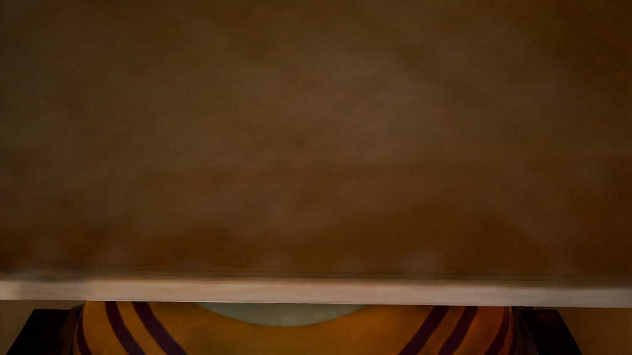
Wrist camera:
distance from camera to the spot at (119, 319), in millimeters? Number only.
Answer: 110
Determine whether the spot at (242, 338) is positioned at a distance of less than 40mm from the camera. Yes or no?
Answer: no
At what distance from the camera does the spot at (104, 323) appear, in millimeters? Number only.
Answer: 111
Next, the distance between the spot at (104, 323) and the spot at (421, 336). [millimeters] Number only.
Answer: 51
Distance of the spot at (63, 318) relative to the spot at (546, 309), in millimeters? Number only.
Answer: 86
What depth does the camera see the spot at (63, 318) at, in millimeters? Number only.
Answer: 120
